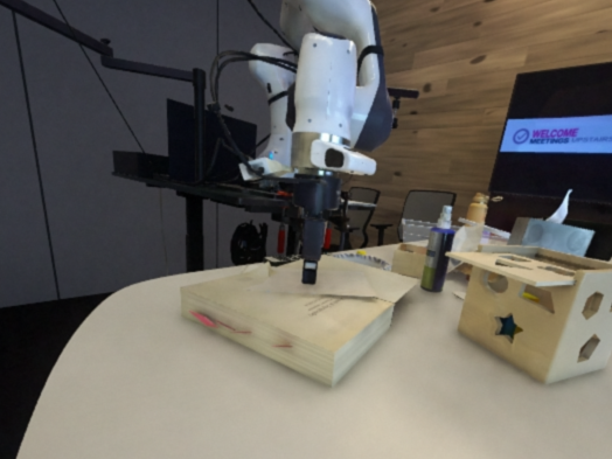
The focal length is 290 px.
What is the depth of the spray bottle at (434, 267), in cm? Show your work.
Real size ≈ 13.8 cm
Endpoints: (430, 291), (443, 228)
Size in the image = √((443 - 430)² + (291 - 228)²) = 64 px
Depth = focal length · real size / size in the image = 290 · 13.8 / 64 = 62.5 cm
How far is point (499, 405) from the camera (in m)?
0.300
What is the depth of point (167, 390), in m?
0.266
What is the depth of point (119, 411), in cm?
23.7
